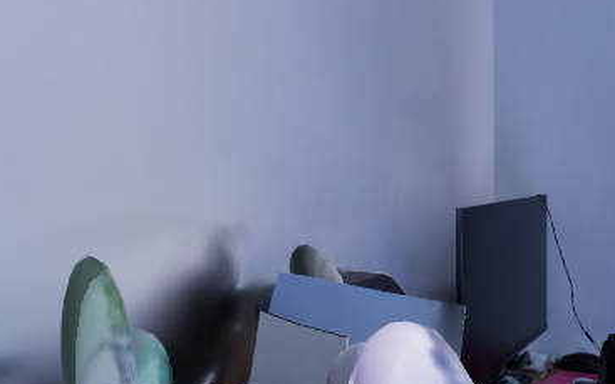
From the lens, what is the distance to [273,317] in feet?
2.442

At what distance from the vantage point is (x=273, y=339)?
0.745 metres

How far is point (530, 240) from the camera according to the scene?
59.11 inches

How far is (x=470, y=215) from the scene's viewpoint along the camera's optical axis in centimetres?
118.8

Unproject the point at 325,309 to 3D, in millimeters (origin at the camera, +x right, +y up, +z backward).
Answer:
(22, -136, -802)

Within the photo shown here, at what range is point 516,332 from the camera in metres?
1.423

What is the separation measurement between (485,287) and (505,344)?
17.9 centimetres

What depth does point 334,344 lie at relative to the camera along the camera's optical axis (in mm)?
695

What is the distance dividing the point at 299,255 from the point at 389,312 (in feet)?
0.535

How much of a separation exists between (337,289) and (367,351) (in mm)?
384

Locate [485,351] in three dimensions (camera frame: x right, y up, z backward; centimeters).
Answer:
(33.0, -29.7, -125.7)

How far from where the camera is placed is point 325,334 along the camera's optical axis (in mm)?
701

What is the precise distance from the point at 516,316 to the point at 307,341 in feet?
2.755

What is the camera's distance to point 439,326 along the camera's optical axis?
0.759 meters

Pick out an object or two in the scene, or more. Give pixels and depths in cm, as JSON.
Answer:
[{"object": "black monitor", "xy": [503, 240], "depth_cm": 134.4}]
